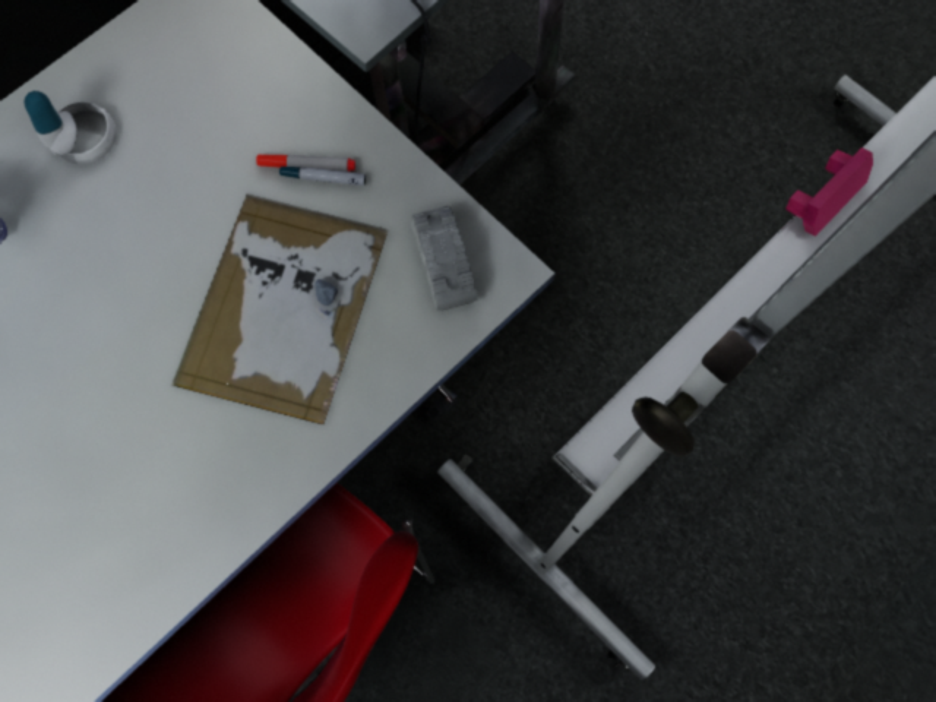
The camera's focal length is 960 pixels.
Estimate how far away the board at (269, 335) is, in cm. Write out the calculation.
Physical span ≈ 29.1 cm
Edge pixels: (247, 405), (312, 209)
Span in the image = √((312 − 247)² + (405 − 209)²) = 206 px
Distance from the camera = focal length × physical span ÷ span in the image = 960 × 29.1 ÷ 206 = 135.6 cm
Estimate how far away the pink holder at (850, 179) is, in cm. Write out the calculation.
Physical span ≈ 13.7 cm
Edge pixels: (801, 218), (867, 150)
Span in the image = √((867 − 801)² + (218 − 150)²) = 95 px
Distance from the camera = focal length × physical span ÷ span in the image = 960 × 13.7 ÷ 95 = 138.4 cm
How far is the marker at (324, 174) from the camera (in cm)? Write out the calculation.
Physical span ≈ 9.3 cm
Edge pixels: (300, 172), (365, 180)
Span in the image = √((365 − 300)² + (180 − 172)²) = 65 px
Distance from the camera = focal length × physical span ÷ span in the image = 960 × 9.3 ÷ 65 = 137.4 cm
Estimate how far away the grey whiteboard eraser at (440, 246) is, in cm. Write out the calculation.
Physical span ≈ 13.8 cm
Edge pixels: (430, 210), (458, 305)
Span in the image = √((458 − 430)² + (305 − 210)²) = 99 px
Distance from the camera = focal length × physical span ÷ span in the image = 960 × 13.8 ÷ 99 = 133.8 cm
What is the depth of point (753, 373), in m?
2.052
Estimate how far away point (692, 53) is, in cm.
229.8
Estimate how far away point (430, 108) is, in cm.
207.6
